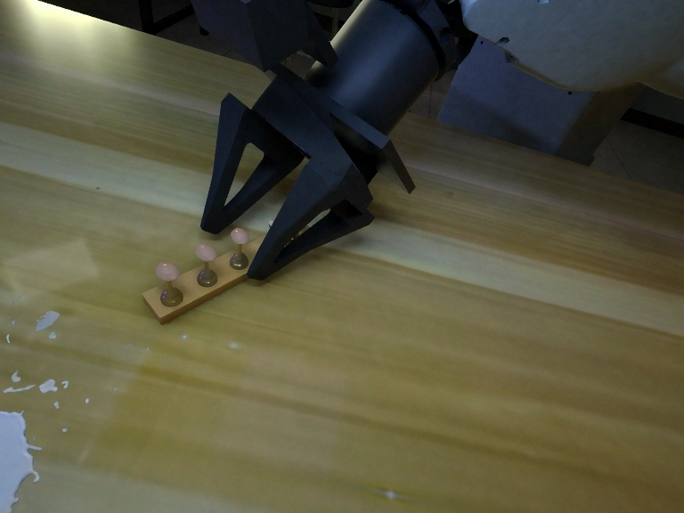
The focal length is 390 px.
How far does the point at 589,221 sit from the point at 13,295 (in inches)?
17.22

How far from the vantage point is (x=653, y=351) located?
26.8 cm

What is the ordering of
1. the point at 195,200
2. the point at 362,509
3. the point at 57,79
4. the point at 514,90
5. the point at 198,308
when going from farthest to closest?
the point at 514,90
the point at 57,79
the point at 195,200
the point at 198,308
the point at 362,509

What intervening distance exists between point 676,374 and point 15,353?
38.3 centimetres

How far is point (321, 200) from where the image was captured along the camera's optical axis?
0.19 meters

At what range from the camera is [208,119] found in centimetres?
34.7

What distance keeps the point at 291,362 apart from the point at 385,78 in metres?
0.15

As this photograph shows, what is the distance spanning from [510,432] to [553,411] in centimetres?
3.4

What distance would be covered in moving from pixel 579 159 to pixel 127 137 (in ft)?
1.86

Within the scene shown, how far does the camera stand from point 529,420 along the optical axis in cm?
21.3

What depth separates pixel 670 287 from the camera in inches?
12.70

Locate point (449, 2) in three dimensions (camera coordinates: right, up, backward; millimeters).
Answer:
(61, 144, -220)

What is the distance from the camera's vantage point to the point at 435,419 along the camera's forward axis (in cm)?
20.2

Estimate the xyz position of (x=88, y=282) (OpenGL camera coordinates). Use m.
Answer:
(-0.139, -0.014, -0.213)

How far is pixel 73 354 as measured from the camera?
18.6cm

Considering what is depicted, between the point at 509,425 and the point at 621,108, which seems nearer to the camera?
the point at 509,425

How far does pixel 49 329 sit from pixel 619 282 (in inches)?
15.22

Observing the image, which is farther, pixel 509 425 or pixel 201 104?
pixel 201 104

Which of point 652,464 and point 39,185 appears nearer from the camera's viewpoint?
point 652,464

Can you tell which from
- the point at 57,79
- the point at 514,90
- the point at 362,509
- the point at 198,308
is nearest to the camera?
the point at 362,509

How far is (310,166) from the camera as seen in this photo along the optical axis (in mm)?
186

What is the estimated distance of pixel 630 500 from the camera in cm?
19.4

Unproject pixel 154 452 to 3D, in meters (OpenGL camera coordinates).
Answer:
(-0.080, -0.084, -0.165)
